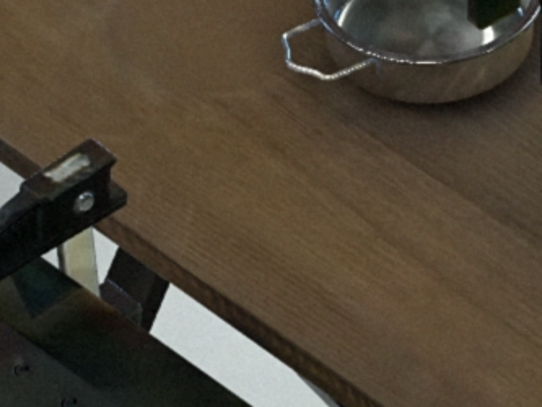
[request] Depth reading at the spot at pixel (x=327, y=334)?
(A) 0.96 meters (B) 1.75 meters (C) 3.21 meters
[reply] B
[request] What's the depth to the spot at pixel (x=145, y=293)?
(A) 1.15 meters (B) 4.42 meters (C) 8.67 meters (D) 2.25 meters
[reply] D
[request] What depth does the camera see the spot at pixel (x=342, y=103) at?
(A) 1.10 meters (B) 1.85 meters
[reply] B
[request] What is the depth value of the spot at pixel (x=5, y=301)?
(A) 1.67 meters (B) 6.27 meters (C) 3.23 meters
[reply] A
[request] Along the viewing direction, how far away is the spot at pixel (x=316, y=116)?
(A) 3.29 meters (B) 1.85 meters (C) 5.86 meters (D) 1.04 meters
[reply] B
